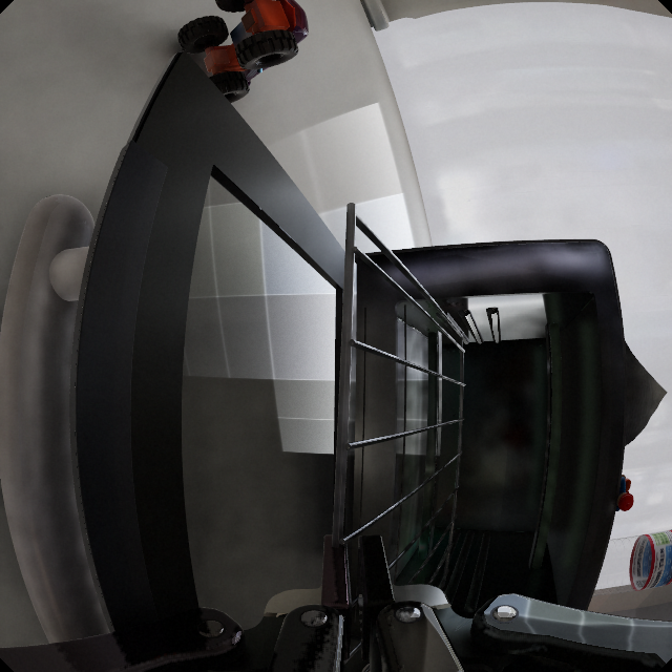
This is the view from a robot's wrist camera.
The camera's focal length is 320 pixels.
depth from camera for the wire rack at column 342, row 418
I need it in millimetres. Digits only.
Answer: 84
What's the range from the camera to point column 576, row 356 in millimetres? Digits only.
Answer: 219
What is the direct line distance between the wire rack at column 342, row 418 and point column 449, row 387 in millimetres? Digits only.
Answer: 325
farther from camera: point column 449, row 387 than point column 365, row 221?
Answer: Yep
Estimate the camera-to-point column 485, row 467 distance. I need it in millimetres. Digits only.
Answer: 335
